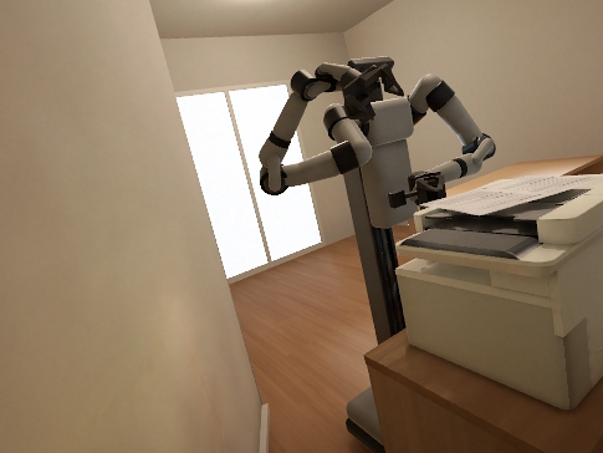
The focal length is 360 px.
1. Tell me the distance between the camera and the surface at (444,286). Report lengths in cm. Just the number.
73
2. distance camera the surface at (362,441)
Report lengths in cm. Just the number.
146
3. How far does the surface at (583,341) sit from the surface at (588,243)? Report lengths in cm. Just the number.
16
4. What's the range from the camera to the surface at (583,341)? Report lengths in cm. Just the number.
59
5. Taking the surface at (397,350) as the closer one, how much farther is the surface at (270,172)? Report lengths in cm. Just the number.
16
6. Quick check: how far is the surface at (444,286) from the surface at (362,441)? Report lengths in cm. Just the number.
105
